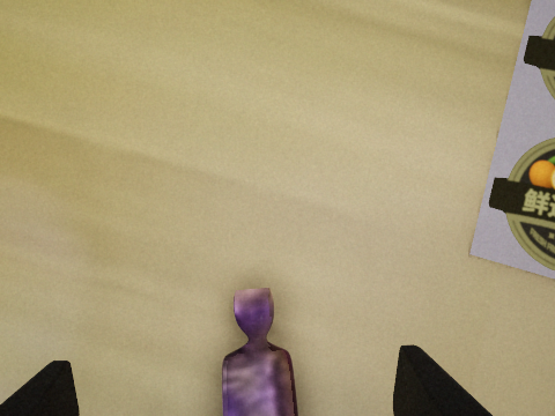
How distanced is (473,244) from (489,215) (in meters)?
0.012

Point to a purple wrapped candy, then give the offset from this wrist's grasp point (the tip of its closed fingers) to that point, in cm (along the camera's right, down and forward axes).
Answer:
[263,370], offset (0.3, 2.0, 9.5)

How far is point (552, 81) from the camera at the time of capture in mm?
248

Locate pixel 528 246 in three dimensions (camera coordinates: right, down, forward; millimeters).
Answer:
(84, 13, 238)

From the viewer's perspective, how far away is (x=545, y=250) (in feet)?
0.781

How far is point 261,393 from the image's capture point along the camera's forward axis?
0.216 m

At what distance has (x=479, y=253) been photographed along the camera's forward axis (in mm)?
237

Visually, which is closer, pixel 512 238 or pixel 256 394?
pixel 256 394

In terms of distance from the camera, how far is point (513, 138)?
24.4 cm

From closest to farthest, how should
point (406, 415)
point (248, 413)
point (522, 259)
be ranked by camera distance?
1. point (406, 415)
2. point (248, 413)
3. point (522, 259)

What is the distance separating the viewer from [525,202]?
0.241 m

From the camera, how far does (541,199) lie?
0.241 metres

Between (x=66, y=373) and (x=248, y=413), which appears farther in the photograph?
(x=248, y=413)

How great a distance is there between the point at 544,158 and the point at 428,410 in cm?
16.6

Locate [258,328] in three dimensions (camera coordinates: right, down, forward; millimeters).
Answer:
(-6, 38, 223)

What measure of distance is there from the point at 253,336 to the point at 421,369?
12.0 cm

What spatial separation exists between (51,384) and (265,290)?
0.121 m

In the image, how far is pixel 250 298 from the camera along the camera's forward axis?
0.223 meters
